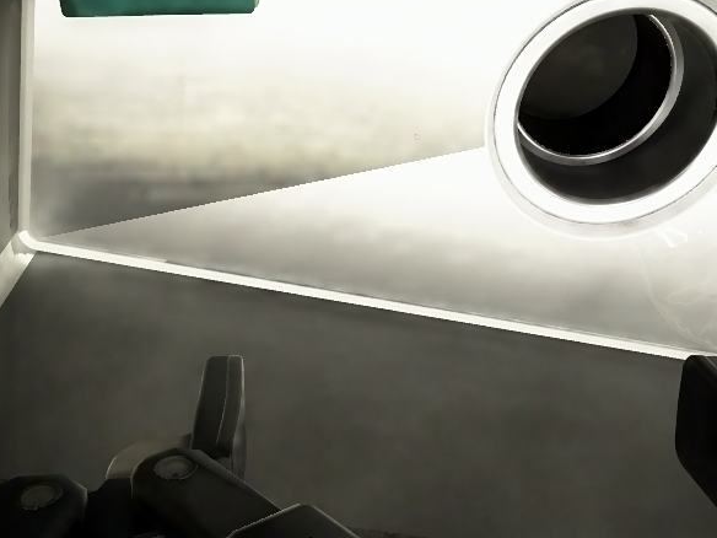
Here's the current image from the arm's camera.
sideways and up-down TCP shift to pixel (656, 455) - Right by 11.5 cm; down by 10.5 cm
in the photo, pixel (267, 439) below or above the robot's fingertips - Below
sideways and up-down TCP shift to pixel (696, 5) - Right by 12.9 cm; up by 7.6 cm
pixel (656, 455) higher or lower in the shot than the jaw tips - Lower
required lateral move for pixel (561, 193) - Right
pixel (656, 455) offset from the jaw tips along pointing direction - 14.0 cm
